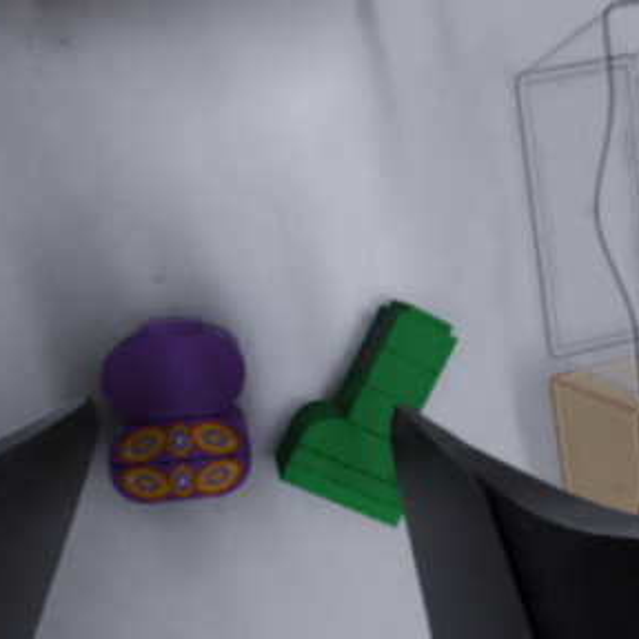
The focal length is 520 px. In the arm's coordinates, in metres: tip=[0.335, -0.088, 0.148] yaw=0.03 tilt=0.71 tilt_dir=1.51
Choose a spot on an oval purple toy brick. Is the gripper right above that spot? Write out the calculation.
Oval purple toy brick: at (185, 378)
Where the gripper would land: (234, 332)
Offset right in the picture ≈ -0.023 m
Offset up in the picture ≈ -0.016 m
Picture right, in the arm's axes = (cos(yaw), sin(yaw)) = (cos(0.03), sin(0.03)) = (1.000, 0.030)
Picture up, in the arm's axes = (-sin(yaw), cos(yaw)) = (-0.030, 1.000)
Move = offset right × picture right + offset up × picture up = -0.023 × (1.000, 0.030) + (-0.016) × (-0.030, 1.000) = (-0.023, -0.017) m
Goal = tip + move = (0.335, -0.088) + (-0.023, -0.017) = (0.312, -0.105) m
Length of the move = √((-0.023)² + (-0.017)²) = 0.029 m
Lined up (within 0.02 m)? 0.029 ≥ 0.02, so no
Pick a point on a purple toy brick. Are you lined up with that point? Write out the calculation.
Purple toy brick: at (151, 449)
Where the gripper would land: (234, 332)
Offset right in the picture ≈ -0.037 m
Offset up in the picture ≈ -0.050 m
Picture right, in the arm's axes = (cos(yaw), sin(yaw)) = (cos(0.03), sin(0.03)) = (1.000, 0.030)
Picture up, in the arm's axes = (-sin(yaw), cos(yaw)) = (-0.030, 1.000)
Move = offset right × picture right + offset up × picture up = -0.037 × (1.000, 0.030) + (-0.050) × (-0.030, 1.000) = (-0.035, -0.051) m
Goal = tip + move = (0.335, -0.088) + (-0.035, -0.051) = (0.300, -0.139) m
Length of the move = √((-0.035)² + (-0.051)²) = 0.062 m
Lined up (within 0.02 m)? 0.062 ≥ 0.02, so no
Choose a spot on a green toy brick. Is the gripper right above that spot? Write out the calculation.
Green toy brick: at (318, 431)
Where the gripper would land: (234, 332)
Offset right in the picture ≈ 0.040 m
Offset up in the picture ≈ -0.042 m
Picture right, in the arm's axes = (cos(yaw), sin(yaw)) = (cos(0.03), sin(0.03)) = (1.000, 0.030)
Picture up, in the arm's axes = (-sin(yaw), cos(yaw)) = (-0.030, 1.000)
Move = offset right × picture right + offset up × picture up = 0.040 × (1.000, 0.030) + (-0.042) × (-0.030, 1.000) = (0.041, -0.041) m
Goal = tip + move = (0.335, -0.088) + (0.041, -0.041) = (0.376, -0.129) m
Length of the move = √(0.041² + (-0.041)²) = 0.058 m
Lined up (within 0.02 m)? 0.058 ≥ 0.02, so no
